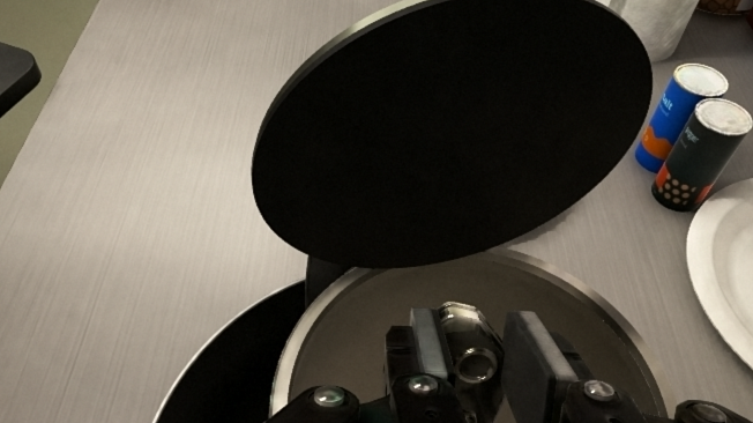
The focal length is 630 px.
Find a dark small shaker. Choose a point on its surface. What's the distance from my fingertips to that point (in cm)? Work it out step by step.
Where the fingertips would meet: pixel (467, 341), depth: about 16.8 cm
Dark small shaker: pixel (720, 124), depth: about 46.3 cm
Forward = object depth - fingertip depth = 46.3 - 16.8 = 29.5 cm
Right of the fingertips: about 23.7 cm
Down from the fingertips: about -10.0 cm
Distance = sqrt(forward^2 + right^2 + down^2) = sqrt(29.5^2 + 23.7^2 + (-10.0)^2) = 39.1 cm
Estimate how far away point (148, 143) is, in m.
0.563
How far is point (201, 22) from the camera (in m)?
0.682
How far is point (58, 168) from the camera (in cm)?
54.3
